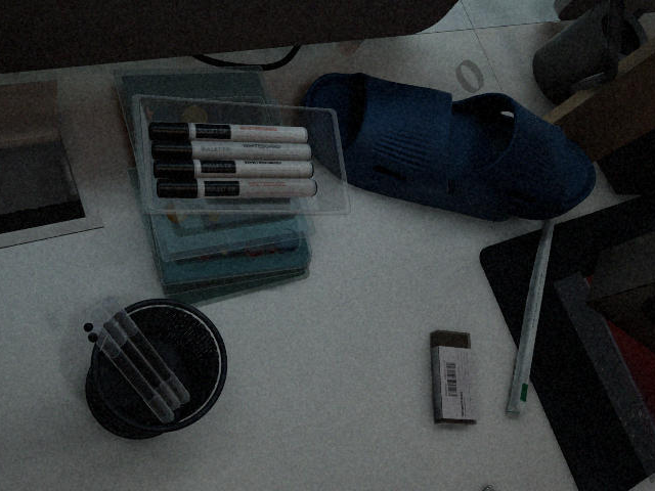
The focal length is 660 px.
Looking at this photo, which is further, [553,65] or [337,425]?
[553,65]

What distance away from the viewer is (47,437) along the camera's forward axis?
0.496 m

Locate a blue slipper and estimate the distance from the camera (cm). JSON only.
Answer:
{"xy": [394, 139], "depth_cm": 64.7}

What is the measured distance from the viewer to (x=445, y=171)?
65.1 cm

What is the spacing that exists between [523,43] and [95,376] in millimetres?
688

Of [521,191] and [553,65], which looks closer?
[521,191]

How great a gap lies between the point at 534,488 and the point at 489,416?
0.081 m

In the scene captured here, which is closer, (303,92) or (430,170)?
(430,170)

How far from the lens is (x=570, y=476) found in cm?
66.7

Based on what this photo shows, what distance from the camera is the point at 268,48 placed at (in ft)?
2.278

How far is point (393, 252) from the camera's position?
2.205 ft

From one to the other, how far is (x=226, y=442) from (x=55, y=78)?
0.355 meters

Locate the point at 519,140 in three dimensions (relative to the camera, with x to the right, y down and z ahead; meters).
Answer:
(0.190, -0.104, 0.647)

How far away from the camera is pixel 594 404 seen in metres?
0.705

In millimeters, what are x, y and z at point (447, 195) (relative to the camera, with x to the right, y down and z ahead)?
(126, -52, 684)

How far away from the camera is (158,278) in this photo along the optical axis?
56.8 centimetres

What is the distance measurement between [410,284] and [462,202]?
0.108 meters

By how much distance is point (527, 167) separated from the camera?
0.661 metres
